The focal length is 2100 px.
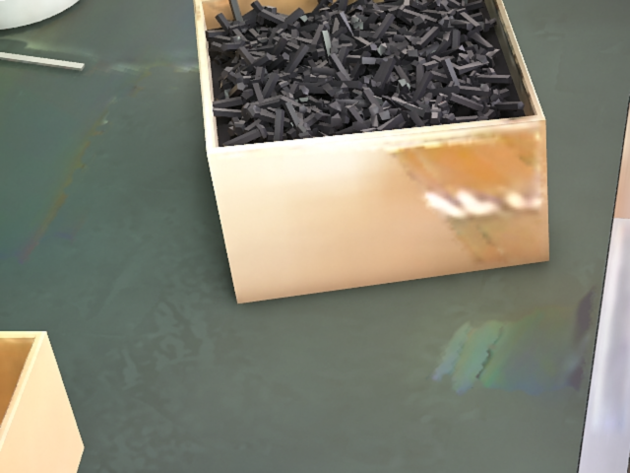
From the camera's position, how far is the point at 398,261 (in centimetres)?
103.6

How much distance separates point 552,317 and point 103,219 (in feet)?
0.816

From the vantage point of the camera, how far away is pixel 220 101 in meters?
1.035

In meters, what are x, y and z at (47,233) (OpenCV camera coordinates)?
(-0.140, -0.002, 1.100)

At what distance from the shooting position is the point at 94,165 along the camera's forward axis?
1.142 m

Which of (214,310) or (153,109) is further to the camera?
(153,109)

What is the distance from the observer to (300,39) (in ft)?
3.500

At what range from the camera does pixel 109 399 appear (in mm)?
997

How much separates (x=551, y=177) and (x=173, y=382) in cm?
23.6

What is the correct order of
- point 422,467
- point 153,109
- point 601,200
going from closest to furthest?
point 422,467, point 601,200, point 153,109

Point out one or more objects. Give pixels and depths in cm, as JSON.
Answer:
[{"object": "thin white strip", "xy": [75, 64], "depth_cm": 121.5}]

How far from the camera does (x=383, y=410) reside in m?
0.975

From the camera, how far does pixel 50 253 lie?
1087 millimetres

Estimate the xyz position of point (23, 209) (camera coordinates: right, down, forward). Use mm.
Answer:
(-156, -14, 1118)

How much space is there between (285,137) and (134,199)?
13.5cm

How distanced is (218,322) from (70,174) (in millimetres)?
155

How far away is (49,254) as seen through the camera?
1.086m

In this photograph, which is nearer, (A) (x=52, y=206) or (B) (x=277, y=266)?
(B) (x=277, y=266)
